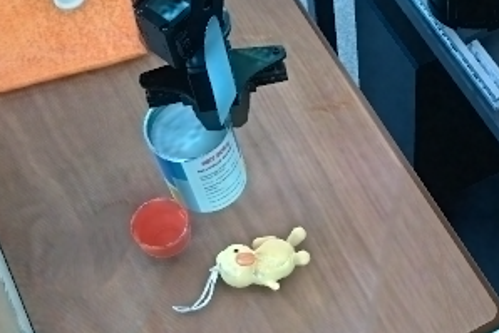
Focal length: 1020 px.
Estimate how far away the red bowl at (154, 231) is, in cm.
85.0
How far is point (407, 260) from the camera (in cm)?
82.3
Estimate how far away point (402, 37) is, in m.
1.22
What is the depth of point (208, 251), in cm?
83.4
